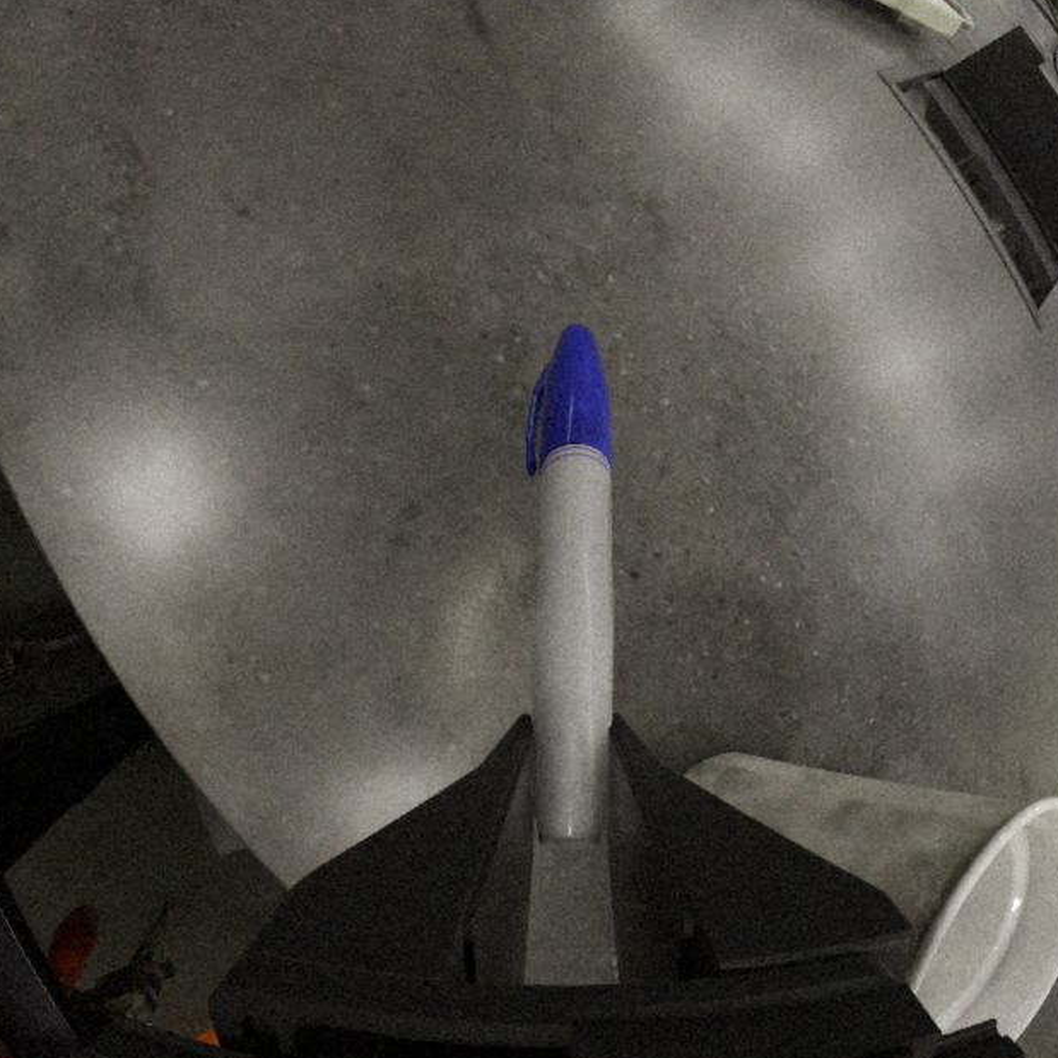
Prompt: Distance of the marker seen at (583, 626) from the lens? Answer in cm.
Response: approx. 12.2 centimeters

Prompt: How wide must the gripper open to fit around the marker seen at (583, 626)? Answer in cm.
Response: approx. 1.5 centimeters

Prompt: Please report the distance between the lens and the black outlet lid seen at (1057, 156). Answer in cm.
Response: approx. 38.6 centimeters

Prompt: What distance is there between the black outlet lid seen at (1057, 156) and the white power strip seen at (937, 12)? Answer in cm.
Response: approx. 15.8 centimeters

